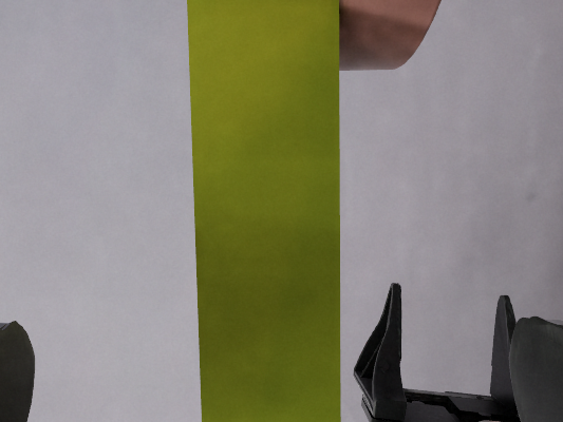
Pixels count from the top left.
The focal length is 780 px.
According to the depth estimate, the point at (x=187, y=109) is 724 mm from the camera.
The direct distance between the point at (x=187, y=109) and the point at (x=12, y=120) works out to 163 mm.
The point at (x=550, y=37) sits 724 mm from the camera.
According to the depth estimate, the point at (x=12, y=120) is 720 mm from the camera.
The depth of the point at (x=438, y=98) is 729 mm.
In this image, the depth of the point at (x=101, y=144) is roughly 726 mm.
